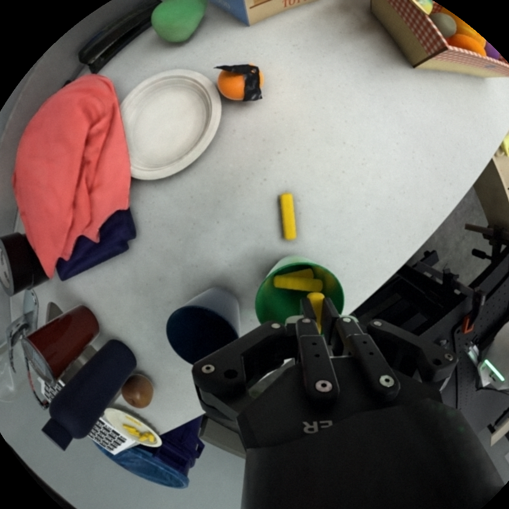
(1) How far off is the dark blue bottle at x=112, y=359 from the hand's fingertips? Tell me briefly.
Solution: 0.329 m from the fingertips.
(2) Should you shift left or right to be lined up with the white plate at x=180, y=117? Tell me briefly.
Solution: From what I can see, left.
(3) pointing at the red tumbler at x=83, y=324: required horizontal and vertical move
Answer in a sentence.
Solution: Move 0.353 m left and 0.083 m down.
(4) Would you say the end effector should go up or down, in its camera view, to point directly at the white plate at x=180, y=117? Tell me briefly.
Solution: Direction: up.
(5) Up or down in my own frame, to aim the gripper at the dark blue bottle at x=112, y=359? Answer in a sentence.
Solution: Go down.
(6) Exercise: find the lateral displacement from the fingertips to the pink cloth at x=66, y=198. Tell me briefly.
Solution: From here, 0.311 m left.
